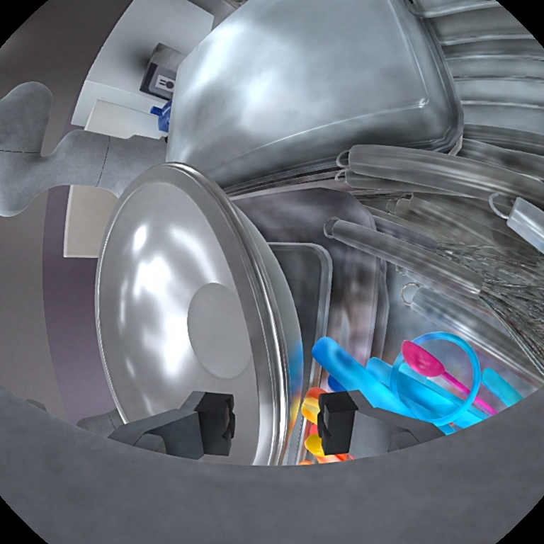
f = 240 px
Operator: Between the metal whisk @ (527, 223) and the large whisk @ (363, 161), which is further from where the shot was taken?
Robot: large whisk
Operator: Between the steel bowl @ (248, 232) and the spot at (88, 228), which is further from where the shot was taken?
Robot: spot at (88, 228)
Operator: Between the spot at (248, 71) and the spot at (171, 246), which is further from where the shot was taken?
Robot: spot at (171, 246)
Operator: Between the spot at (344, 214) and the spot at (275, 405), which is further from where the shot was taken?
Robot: spot at (344, 214)
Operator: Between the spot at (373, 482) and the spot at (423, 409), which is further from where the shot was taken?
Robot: spot at (423, 409)
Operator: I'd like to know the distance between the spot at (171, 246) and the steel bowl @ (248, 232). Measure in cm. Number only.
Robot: 16.2
